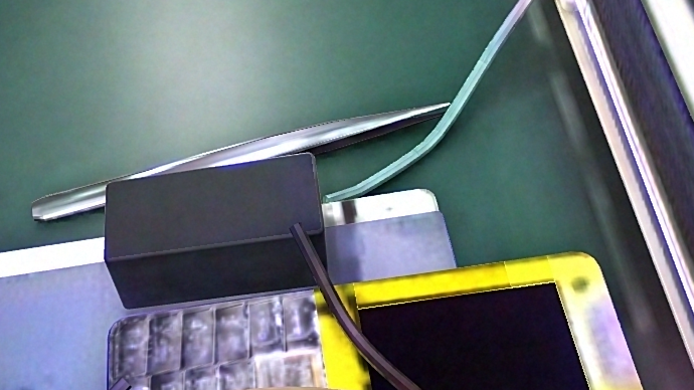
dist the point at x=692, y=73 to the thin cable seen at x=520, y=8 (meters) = 0.070
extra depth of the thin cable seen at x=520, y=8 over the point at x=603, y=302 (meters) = 0.063
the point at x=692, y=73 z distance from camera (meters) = 0.258
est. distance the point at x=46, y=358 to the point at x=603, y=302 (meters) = 0.145
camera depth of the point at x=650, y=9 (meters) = 0.275
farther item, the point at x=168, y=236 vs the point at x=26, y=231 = point at x=26, y=231
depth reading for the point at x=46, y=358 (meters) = 0.264
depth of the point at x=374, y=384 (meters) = 0.241
